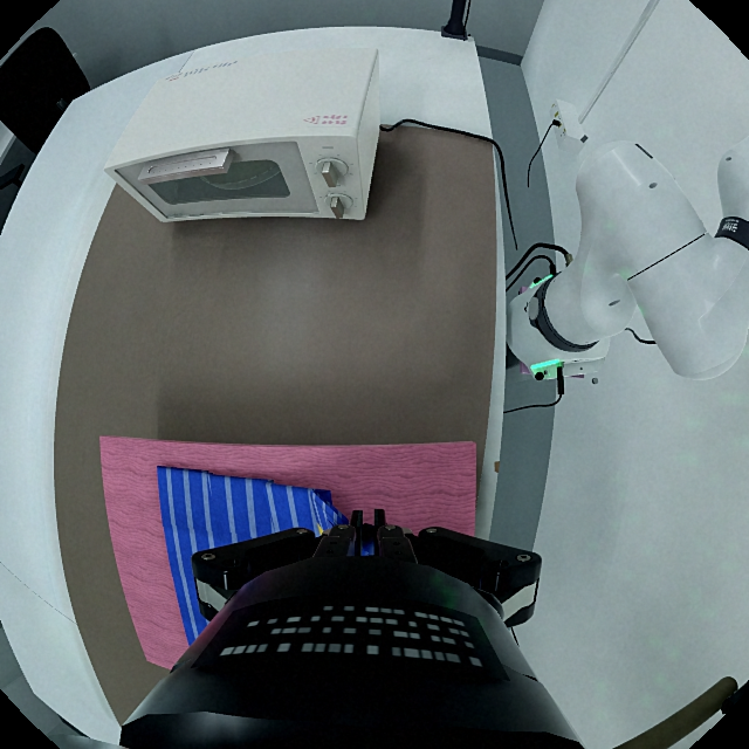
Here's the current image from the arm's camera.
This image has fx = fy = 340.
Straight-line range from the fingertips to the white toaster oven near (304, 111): 39.9 cm.
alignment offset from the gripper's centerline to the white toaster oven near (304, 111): Left by 7.3 cm / up by 38.8 cm.
